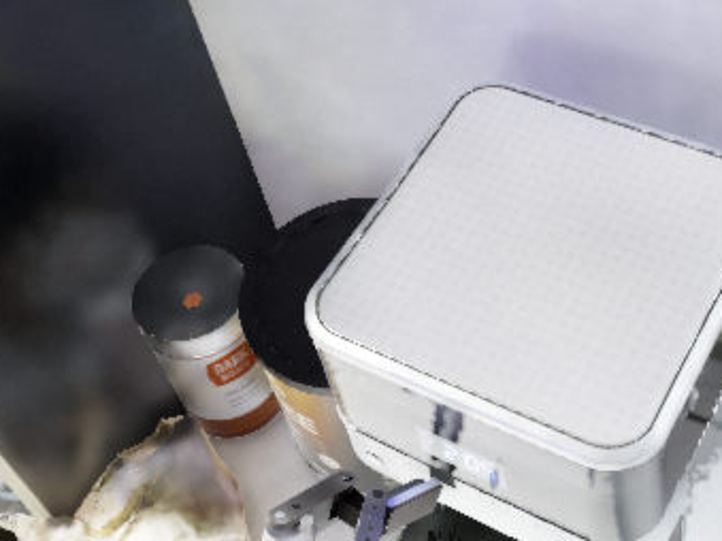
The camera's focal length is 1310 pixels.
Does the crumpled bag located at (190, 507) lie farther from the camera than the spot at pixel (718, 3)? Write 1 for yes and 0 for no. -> 1
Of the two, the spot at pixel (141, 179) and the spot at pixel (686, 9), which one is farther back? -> spot at pixel (141, 179)
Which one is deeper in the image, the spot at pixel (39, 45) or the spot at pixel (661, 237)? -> spot at pixel (39, 45)
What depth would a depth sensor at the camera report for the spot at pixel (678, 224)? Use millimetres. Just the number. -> 667
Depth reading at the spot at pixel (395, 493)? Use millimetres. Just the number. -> 705
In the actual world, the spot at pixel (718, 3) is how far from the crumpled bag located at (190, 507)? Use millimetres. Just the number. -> 523
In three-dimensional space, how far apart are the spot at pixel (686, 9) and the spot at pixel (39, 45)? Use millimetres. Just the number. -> 399
